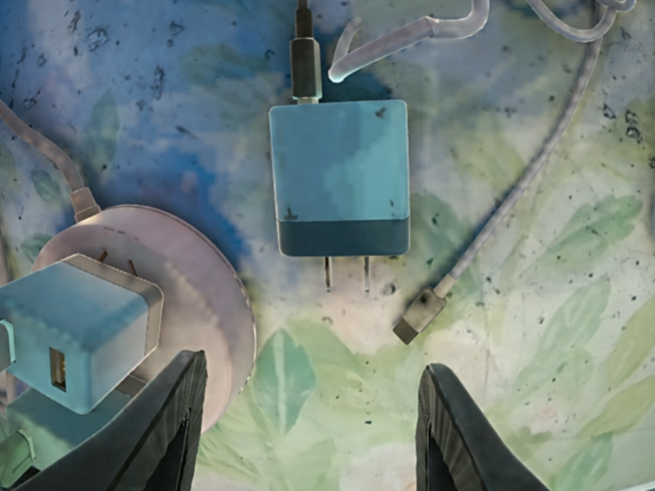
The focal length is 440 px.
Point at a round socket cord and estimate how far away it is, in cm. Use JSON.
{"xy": [75, 184], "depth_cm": 15.1}
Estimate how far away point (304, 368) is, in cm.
16.6
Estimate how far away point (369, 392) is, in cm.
16.5
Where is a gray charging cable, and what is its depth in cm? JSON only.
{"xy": [371, 52], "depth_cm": 7.5}
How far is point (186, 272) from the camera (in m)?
0.14
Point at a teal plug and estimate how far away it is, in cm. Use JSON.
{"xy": [360, 168], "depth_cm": 12.2}
